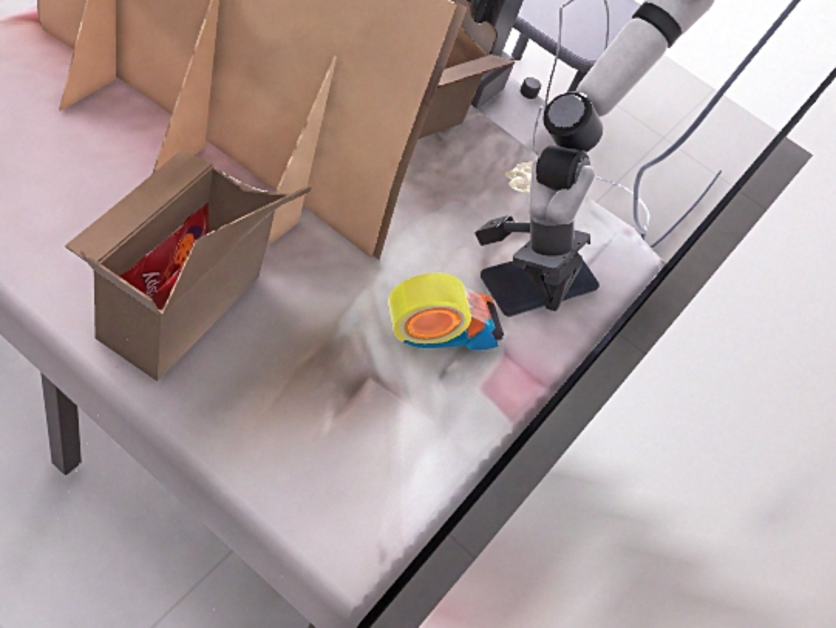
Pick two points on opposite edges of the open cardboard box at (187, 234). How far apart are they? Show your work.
Actual size ≈ 24.7 cm
Opposite edges: (94, 330), (239, 181)
Apparent size = √((239 - 94)² + (330 - 181)²) = 208 px
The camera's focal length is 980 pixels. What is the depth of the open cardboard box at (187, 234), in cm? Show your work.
Distance = focal length · actual size / apparent size = 980 · 24.7 / 208 = 116.4 cm
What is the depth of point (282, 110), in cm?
125.7
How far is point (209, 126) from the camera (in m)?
1.379
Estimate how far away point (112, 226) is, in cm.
110.4
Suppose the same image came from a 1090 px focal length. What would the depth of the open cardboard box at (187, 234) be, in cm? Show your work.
Distance = focal length · actual size / apparent size = 1090 · 24.7 / 208 = 129.4 cm
